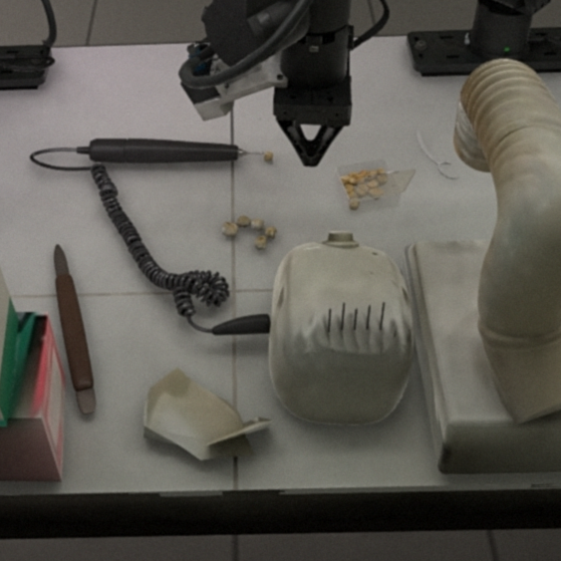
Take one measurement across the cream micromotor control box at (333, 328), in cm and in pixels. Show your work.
True size ≈ 13.7 cm
Edge pixels: (277, 271), (401, 396)
Size in the image = √((401 - 277)² + (396 - 271)²) = 176 px
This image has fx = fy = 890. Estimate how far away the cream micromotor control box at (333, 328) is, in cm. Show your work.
Distance from the camera = focal length · true size / size in the image = 890 · 13.7 / 176 = 69.3 cm
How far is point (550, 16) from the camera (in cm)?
248.1
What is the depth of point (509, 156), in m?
0.588
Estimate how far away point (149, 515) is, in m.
0.679
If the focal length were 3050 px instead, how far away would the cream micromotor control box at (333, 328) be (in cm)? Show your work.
Distance from the camera = focal length · true size / size in the image = 3050 · 13.7 / 176 = 237.4 cm
